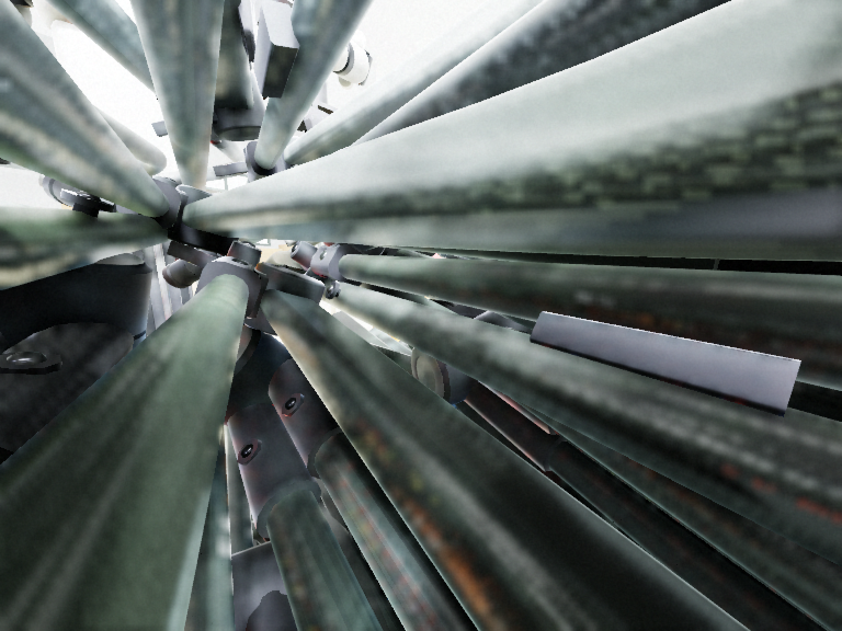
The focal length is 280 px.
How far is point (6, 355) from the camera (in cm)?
6.8
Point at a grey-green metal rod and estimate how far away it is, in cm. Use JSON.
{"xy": [805, 477], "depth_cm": 3.6}
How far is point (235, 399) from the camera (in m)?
0.138
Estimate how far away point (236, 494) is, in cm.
22.9
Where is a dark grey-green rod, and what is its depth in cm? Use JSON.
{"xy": [509, 543], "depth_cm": 3.7}
